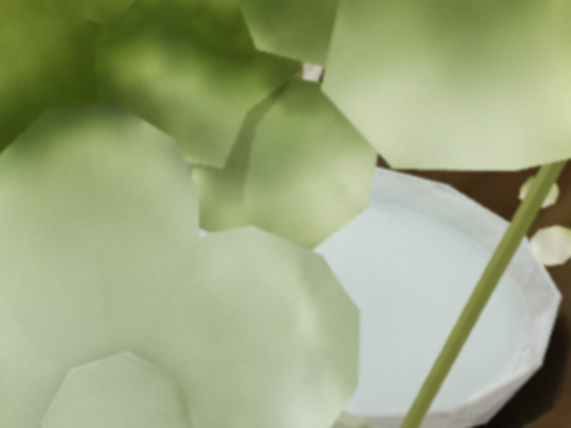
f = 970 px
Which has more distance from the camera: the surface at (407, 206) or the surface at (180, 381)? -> The surface at (407, 206) sits farther back.
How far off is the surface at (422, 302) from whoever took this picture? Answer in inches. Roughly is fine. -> Its depth is about 11 inches.
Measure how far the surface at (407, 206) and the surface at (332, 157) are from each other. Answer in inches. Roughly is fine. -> Roughly 10 inches in a straight line.
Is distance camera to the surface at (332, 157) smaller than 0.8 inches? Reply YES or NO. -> NO
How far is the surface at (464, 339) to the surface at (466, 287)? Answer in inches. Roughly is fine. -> Around 8 inches, point to point.
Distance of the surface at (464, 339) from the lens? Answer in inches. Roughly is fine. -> I'd say 3 inches.
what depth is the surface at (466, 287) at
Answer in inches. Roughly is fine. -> 11 inches or so.
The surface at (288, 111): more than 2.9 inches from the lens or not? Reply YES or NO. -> NO
